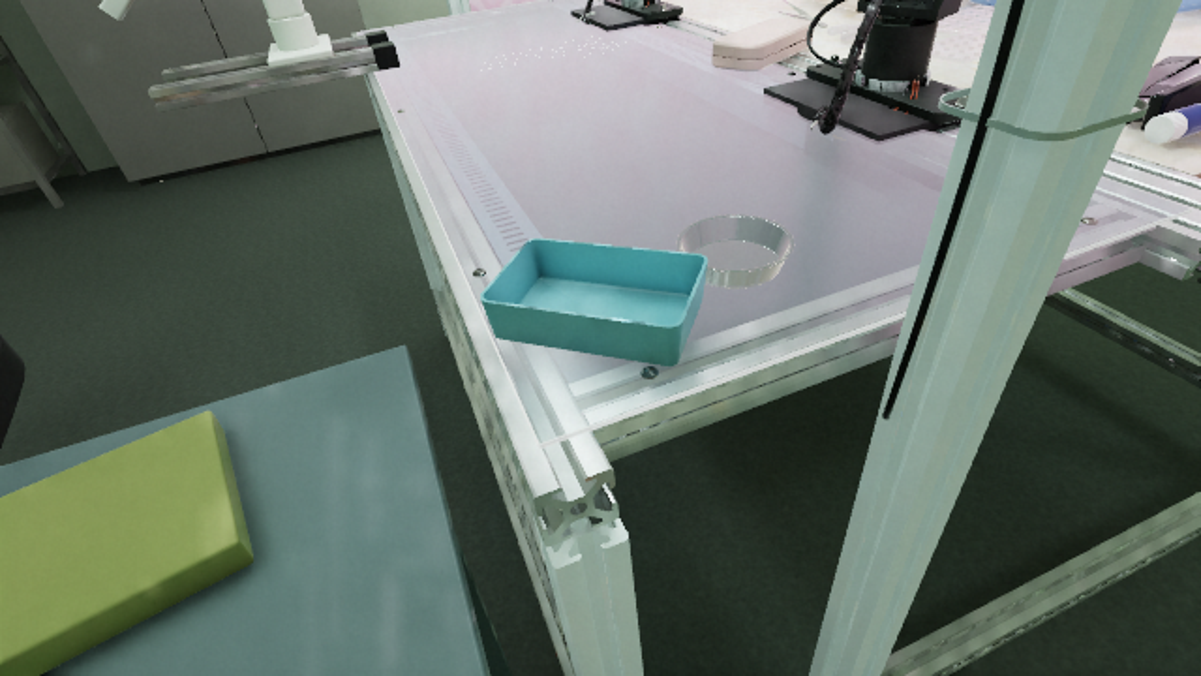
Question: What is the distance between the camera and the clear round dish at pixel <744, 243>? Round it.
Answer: 43 centimetres.

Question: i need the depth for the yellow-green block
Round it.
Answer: 40 centimetres.

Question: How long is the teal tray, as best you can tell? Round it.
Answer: 12 centimetres.

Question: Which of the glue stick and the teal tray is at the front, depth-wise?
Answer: The teal tray.

